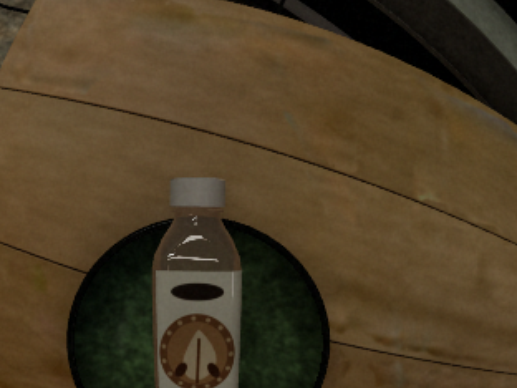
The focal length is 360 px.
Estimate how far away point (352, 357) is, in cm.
30.0
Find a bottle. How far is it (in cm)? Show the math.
Position in the image: (181, 266)
Edge pixels: (152, 334), (239, 334)
Span in pixels = 239 - 152 = 87 px
Real span ≈ 5.5 cm
Distance = focal length * real span / span in pixels = 360 * 5.5 / 87 = 22.8 cm
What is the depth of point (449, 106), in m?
0.316
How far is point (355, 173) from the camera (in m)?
0.310
